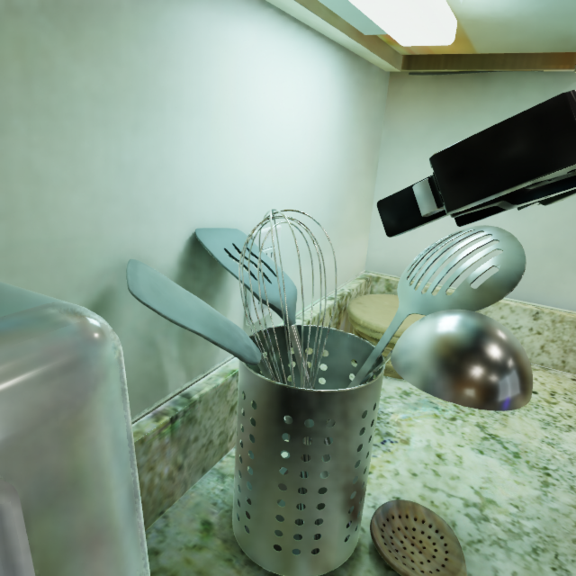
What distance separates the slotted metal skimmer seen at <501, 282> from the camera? 0.321 m
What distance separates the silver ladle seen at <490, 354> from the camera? 0.268 m
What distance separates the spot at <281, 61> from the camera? 0.491 m
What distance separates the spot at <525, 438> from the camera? 0.586 m
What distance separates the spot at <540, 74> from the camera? 0.712 m
